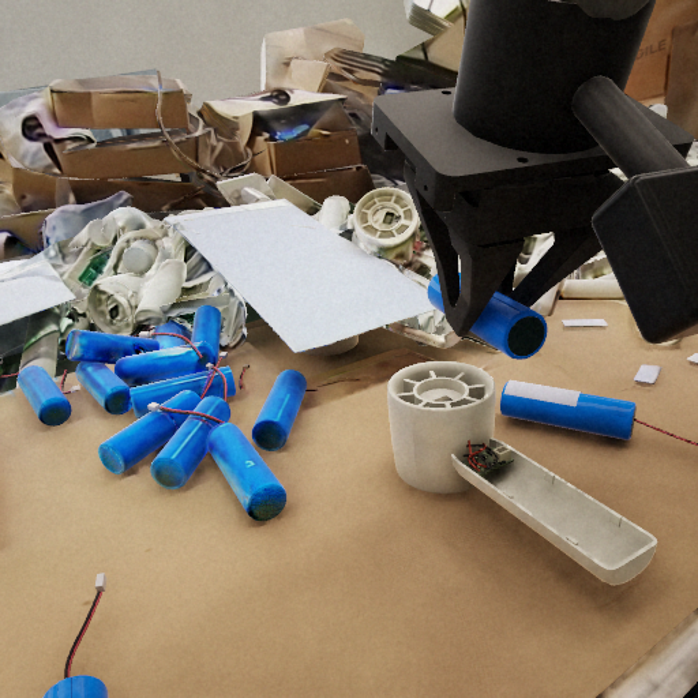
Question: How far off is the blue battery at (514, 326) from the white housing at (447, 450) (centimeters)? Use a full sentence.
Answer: In the real scene, the white housing at (447, 450) and the blue battery at (514, 326) are separated by 8 centimeters, point to point.

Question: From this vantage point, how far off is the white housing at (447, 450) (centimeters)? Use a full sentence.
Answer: The white housing at (447, 450) has a depth from the camera of 30 centimeters.

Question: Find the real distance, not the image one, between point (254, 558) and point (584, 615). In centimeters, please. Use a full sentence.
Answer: Taking depth into account, point (254, 558) and point (584, 615) are 15 centimeters apart.

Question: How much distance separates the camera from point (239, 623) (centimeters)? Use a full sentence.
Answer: As far as I can tell, point (239, 623) is 25 centimeters from the camera.

